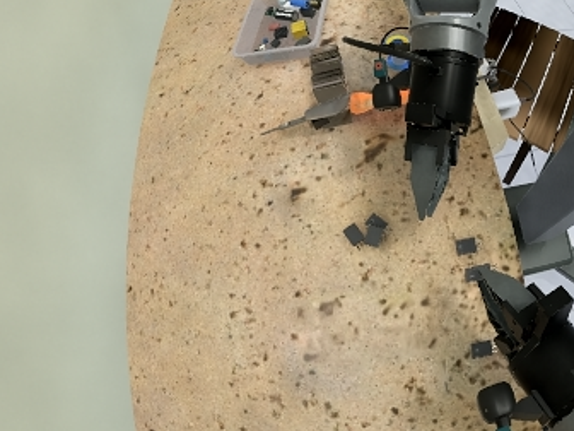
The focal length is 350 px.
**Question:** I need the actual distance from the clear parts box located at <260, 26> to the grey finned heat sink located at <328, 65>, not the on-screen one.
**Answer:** 0.244 meters.

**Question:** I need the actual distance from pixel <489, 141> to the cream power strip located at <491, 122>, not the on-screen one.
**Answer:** 0.032 meters.

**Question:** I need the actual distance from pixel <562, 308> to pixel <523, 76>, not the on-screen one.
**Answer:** 0.816 meters.

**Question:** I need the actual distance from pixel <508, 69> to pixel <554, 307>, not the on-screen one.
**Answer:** 0.825 meters.

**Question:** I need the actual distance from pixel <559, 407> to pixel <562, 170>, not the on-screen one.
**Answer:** 0.511 meters.

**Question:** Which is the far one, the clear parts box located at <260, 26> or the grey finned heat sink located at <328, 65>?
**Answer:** The clear parts box.

